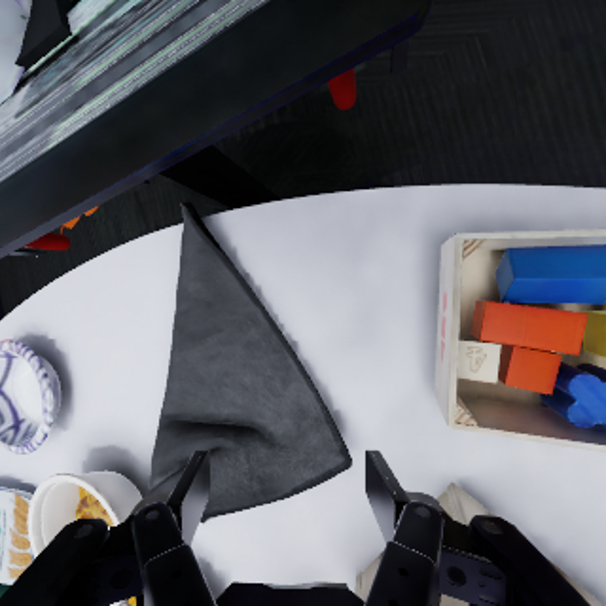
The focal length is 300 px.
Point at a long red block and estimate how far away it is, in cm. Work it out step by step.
Location: (517, 322)
Opposite edges: (525, 346), (531, 306)
Size in pixels = sqrt((531 - 525)^2 + (346 - 306)^2) = 40 px
Physical size: about 2.8 cm
Distance = focal length * physical size / size in pixels = 300 * 2.8 / 40 = 21.0 cm
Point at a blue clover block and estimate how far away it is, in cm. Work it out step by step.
Location: (605, 398)
Opposite edges: (586, 427), (594, 365)
Size in pixels = sqrt((594 - 586)^2 + (427 - 365)^2) = 63 px
Physical size: about 4.4 cm
Distance = focal length * physical size / size in pixels = 300 * 4.4 / 63 = 21.0 cm
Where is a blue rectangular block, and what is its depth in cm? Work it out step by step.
Location: (576, 266)
Opposite edges: (561, 246), (561, 302)
Size in pixels = 302 - 246 = 56 px
Physical size: about 3.8 cm
Distance = focal length * physical size / size in pixels = 300 * 3.8 / 56 = 20.4 cm
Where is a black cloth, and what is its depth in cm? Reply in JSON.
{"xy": [298, 445], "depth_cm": 28.4}
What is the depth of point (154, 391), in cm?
36.1
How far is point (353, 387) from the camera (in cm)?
28.4
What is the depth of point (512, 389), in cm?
23.9
